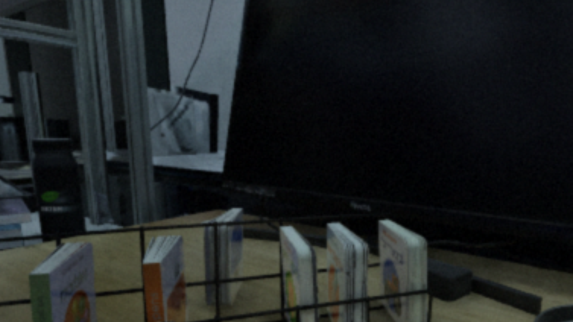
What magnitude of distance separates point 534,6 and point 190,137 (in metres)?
1.548

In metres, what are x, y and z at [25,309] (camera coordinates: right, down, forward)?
(-0.287, 0.172, 0.499)

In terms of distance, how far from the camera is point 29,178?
6.530 feet

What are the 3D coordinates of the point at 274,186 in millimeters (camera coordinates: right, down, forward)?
(-13, 53, 805)

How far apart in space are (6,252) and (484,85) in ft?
2.607

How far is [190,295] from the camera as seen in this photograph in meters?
0.512

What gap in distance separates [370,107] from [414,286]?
1.247ft

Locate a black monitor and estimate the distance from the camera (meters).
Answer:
(462, 50), 0.581 meters

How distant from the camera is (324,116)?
2.437 ft

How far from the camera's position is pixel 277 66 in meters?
0.845

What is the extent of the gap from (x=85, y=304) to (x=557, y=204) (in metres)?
0.530

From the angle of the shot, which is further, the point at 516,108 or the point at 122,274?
the point at 122,274

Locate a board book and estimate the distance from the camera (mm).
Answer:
[166, 274], 338 mm

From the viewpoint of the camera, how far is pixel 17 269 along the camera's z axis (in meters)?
0.643

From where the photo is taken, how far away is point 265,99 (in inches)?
33.69

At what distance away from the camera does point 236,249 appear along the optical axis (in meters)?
0.504

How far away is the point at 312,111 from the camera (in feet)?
2.508

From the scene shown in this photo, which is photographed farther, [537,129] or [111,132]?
[111,132]

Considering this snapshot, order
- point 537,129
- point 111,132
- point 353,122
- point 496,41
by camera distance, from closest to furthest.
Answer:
point 537,129 → point 496,41 → point 353,122 → point 111,132
